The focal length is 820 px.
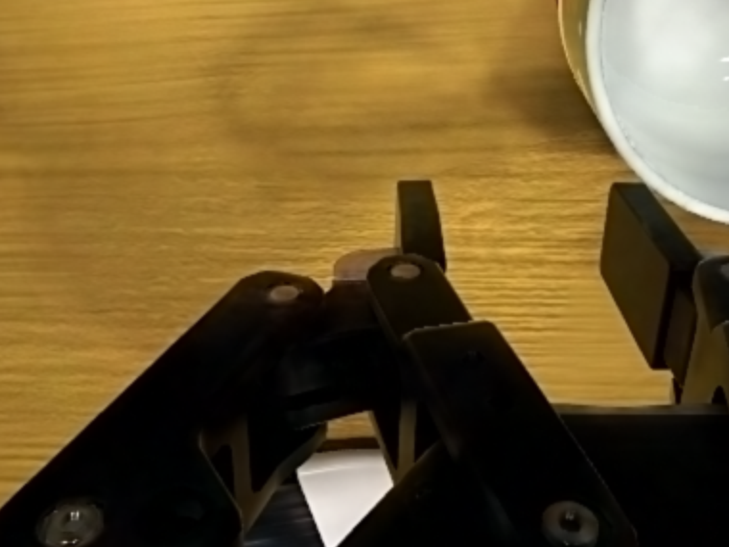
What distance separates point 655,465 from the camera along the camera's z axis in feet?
0.301

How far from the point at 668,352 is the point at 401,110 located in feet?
0.652

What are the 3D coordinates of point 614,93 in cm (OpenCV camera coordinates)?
(8.7, -6.3, 27.8)

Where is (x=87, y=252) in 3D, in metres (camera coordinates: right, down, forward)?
(-0.120, -0.010, 0.358)

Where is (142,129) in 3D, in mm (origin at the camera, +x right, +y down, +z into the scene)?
(-89, -58, 328)

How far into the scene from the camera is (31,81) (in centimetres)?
32.1

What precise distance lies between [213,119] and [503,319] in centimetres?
15.2

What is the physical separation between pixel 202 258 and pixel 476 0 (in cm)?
15.8

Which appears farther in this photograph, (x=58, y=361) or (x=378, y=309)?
(x=58, y=361)

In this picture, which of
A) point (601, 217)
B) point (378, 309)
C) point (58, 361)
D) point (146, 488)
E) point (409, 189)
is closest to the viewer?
point (146, 488)

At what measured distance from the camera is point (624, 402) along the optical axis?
0.381 m

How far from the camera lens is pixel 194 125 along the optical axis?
1.070ft

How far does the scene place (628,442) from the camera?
95 millimetres

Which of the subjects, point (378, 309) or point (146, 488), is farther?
point (378, 309)

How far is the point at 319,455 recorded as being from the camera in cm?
38.7

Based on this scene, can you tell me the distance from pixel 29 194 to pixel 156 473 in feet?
0.949

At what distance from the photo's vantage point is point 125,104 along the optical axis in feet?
1.062

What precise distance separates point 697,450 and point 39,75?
29.7 centimetres

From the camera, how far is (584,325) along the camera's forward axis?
362 mm

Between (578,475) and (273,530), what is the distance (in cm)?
34.2

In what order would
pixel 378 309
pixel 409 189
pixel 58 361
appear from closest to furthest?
pixel 378 309, pixel 409 189, pixel 58 361

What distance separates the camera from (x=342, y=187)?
33.6cm
